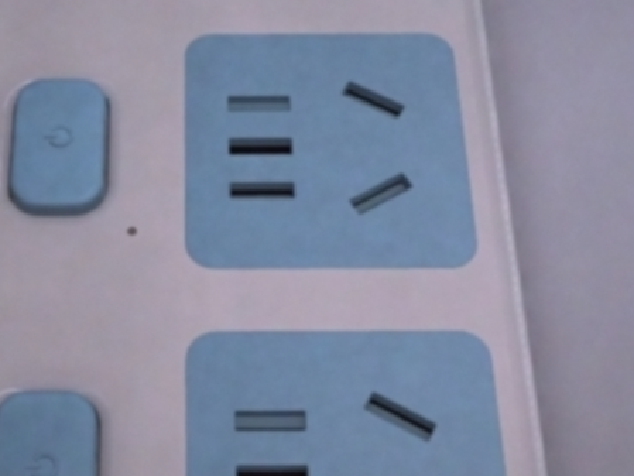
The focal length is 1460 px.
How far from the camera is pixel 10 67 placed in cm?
18.1

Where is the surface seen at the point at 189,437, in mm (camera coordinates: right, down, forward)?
(-14, 22, 159)

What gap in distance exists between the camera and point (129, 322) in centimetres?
16.5

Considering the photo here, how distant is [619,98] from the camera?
0.726ft

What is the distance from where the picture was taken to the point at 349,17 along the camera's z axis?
189 mm

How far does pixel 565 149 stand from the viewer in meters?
0.216

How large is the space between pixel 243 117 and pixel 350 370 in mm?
36

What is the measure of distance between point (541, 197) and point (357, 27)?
4.1cm

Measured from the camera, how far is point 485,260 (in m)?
0.173

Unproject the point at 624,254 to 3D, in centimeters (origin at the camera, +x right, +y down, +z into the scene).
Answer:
(4.2, 0.2, 20.8)

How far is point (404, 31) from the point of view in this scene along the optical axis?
188mm

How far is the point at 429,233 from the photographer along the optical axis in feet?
0.570

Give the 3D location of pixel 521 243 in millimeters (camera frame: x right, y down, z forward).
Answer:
(28, 1, 208)

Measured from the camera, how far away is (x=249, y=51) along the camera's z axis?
0.185m

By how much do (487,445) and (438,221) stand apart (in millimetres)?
28
